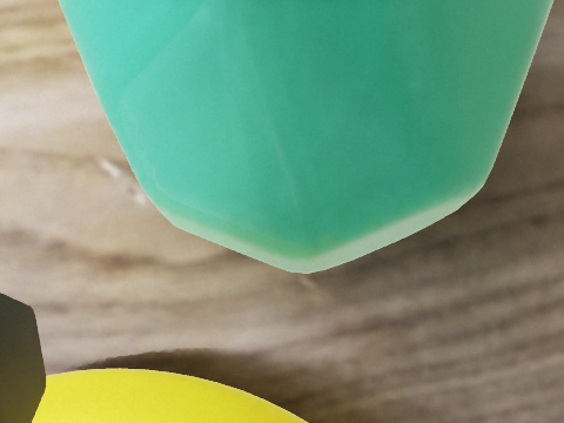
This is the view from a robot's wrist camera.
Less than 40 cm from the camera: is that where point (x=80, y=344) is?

yep

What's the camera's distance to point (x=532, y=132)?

Roughly 17.9 cm.

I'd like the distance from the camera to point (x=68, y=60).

It's about 18.4 cm away.

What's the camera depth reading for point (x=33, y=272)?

Somewhere near 17.5 cm.

